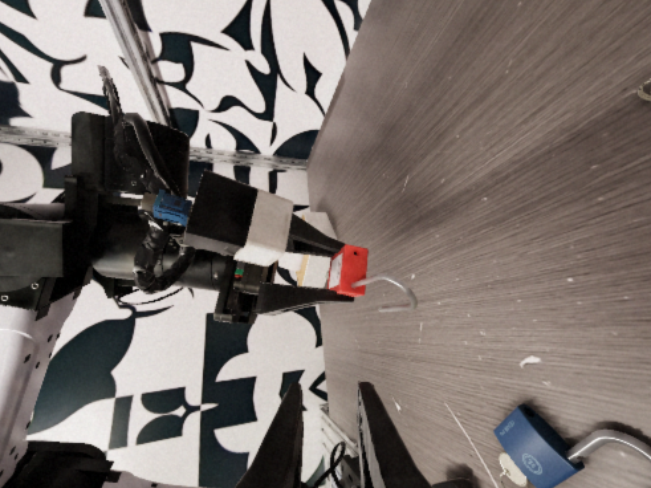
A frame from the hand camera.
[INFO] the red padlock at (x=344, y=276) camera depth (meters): 0.191
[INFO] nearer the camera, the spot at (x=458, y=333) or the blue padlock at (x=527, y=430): blue padlock at (x=527, y=430)
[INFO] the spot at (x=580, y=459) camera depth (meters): 0.147
